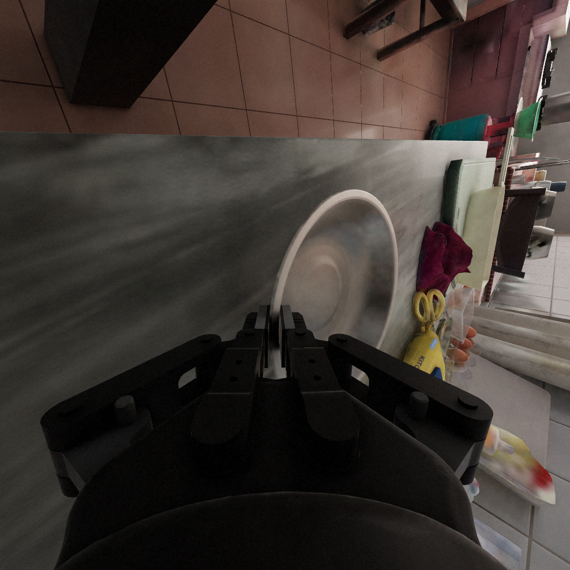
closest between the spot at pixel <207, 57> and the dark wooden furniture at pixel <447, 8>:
spot at pixel <207, 57>
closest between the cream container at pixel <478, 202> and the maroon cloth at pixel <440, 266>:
maroon cloth
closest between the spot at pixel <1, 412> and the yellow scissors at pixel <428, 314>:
spot at pixel <1, 412>
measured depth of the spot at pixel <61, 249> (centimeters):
12
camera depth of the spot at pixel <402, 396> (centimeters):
8
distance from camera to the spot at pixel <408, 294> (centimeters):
47
